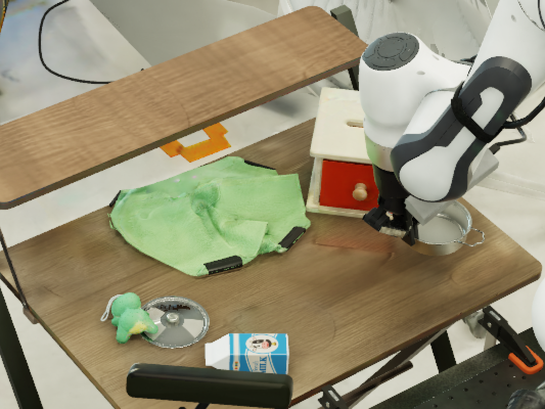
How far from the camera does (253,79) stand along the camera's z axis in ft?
8.511

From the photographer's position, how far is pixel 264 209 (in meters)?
2.559

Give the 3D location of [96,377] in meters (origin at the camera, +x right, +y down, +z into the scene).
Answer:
(-0.224, 0.221, 2.312)

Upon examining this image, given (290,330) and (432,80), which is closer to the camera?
(432,80)

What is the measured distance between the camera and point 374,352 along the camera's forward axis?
236.8cm

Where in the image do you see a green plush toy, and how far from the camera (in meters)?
(127, 316), 2.348 meters

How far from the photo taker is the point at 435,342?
282.8 centimetres

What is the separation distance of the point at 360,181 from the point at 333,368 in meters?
0.312

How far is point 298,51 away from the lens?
2650 mm

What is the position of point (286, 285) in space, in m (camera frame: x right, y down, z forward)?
(0.019, 0.110, 2.457)

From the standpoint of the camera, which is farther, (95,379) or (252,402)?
(95,379)

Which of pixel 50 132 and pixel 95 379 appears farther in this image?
pixel 50 132

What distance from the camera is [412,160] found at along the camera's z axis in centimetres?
211.0

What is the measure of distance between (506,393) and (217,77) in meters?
0.638

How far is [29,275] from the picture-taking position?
245.0cm

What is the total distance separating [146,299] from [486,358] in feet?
1.501

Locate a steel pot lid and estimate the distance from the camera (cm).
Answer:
[172,313], 238.5 cm

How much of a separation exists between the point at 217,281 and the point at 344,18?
1.656 feet

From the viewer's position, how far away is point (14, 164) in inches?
95.64

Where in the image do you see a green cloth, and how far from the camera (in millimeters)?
[197, 237], 2501 millimeters
